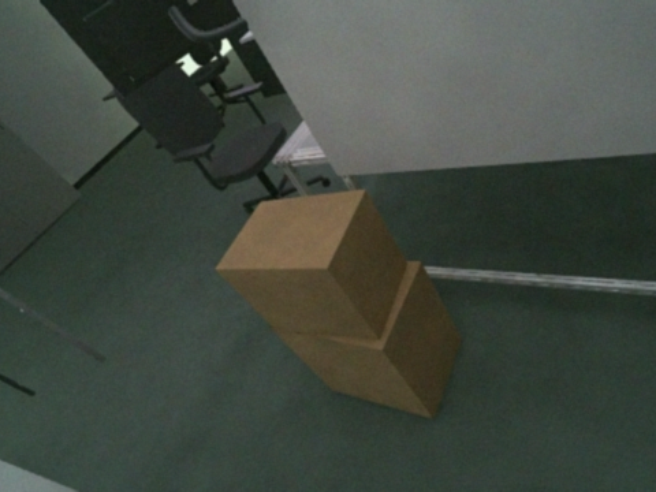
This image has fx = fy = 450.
Please report the distance between the lens and the spot at (354,435). Use m. Just the number.
1.60
Please report the distance between the lens and the spot at (495,217). Use m. Just the number.
1.99
Please report the distance between the lens and the spot at (392,7). Use m. Just the number.
0.96
